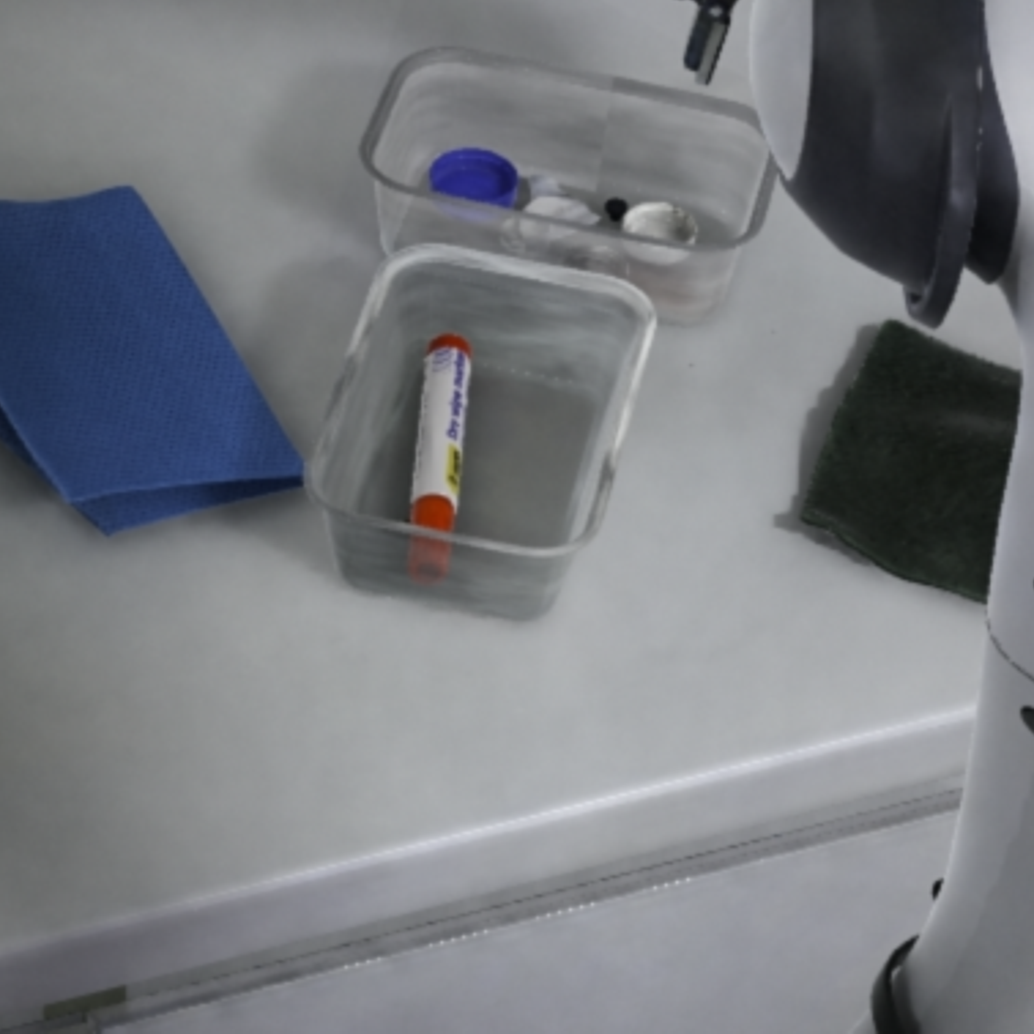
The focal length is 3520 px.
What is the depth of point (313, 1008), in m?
1.320
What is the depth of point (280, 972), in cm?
130.9
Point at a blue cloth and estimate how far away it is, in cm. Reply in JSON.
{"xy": [97, 389], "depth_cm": 142.0}
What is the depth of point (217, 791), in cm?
129.1
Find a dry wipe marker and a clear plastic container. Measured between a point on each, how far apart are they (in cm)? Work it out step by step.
Dry wipe marker: at (447, 430), depth ≈ 142.3 cm
Clear plastic container: at (556, 329), depth ≈ 146.6 cm
Difference across the image ≈ 6.1 cm
Depth difference = 146.6 − 142.3 = 4.3 cm
Distance = √(difference across the image² + depth difference²) = √(6.1² + 4.3²) = 7.5 cm
